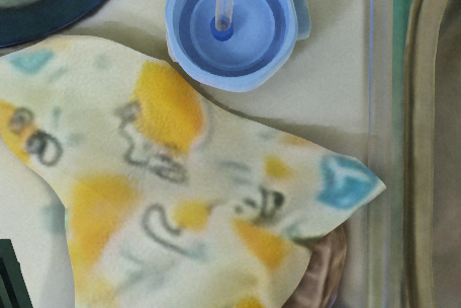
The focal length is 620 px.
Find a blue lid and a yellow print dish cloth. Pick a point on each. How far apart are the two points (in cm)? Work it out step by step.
Blue lid: pixel (234, 28), depth ≈ 30.3 cm
Yellow print dish cloth: pixel (142, 207), depth ≈ 29.1 cm
Difference in the image plane ≈ 9.6 cm
Depth difference = 30.3 − 29.1 = 1.2 cm
Distance = √(difference in the image plane² + depth difference²) = √(9.6² + 1.2²) = 9.7 cm
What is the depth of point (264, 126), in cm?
31.7
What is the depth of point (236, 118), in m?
0.319
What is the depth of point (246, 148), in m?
0.313
